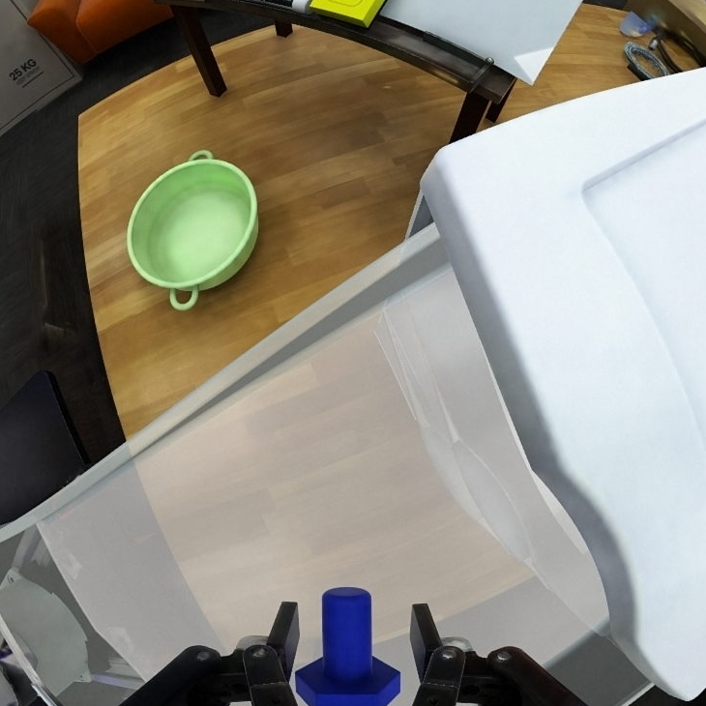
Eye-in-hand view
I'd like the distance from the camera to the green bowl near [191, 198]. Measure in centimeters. Somewhere near 41.6 cm.
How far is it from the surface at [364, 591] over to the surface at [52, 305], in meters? It comes to 1.572 m.
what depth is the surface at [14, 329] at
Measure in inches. Estimated at 44.6 in.
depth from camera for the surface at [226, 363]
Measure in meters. It's roughly 0.396 m from the lens.
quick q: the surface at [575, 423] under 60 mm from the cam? No
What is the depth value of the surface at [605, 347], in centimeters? Close to 8.8 cm.
